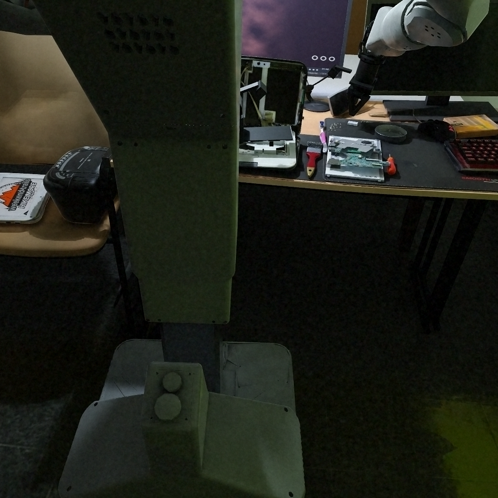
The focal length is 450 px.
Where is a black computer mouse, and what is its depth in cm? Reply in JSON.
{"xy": [446, 132], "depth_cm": 128.3}
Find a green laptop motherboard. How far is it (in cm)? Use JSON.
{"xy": [363, 151], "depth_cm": 116.8}
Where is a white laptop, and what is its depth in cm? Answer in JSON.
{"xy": [18, 205], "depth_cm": 138.5}
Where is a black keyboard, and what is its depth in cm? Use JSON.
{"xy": [471, 161], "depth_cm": 113.0}
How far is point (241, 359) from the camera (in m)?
1.26
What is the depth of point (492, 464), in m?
1.29
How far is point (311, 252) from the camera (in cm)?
204.1
